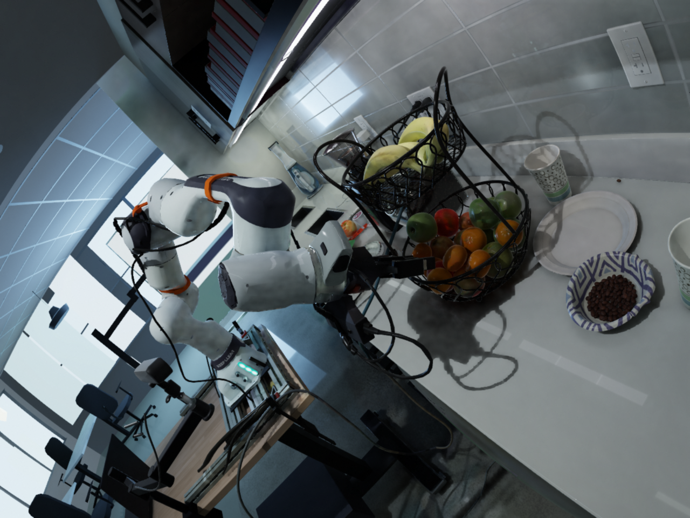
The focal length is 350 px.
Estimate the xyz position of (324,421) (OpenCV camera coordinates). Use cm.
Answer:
(-12.8, 99.9, 199.3)

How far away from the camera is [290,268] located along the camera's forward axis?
49.0 cm

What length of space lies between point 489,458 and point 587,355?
101.2 cm

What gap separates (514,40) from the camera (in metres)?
0.539

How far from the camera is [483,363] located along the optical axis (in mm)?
561

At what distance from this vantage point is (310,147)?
6.367ft

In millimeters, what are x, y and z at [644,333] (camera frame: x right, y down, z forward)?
(434, 107, 368)

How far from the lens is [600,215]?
563 mm

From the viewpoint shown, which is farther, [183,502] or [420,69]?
[183,502]

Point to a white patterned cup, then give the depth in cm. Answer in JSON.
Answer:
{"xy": [544, 168], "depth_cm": 61.6}

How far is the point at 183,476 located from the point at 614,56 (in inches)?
64.85

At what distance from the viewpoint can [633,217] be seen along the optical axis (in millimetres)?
478

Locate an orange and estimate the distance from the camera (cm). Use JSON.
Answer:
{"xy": [453, 256], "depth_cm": 64.1}

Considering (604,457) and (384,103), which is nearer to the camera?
(604,457)

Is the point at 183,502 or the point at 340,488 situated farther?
the point at 340,488

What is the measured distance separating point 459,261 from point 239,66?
0.734 m

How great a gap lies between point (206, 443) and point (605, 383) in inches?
47.27

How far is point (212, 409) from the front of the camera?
0.550 metres

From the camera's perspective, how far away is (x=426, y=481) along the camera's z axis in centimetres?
120.0
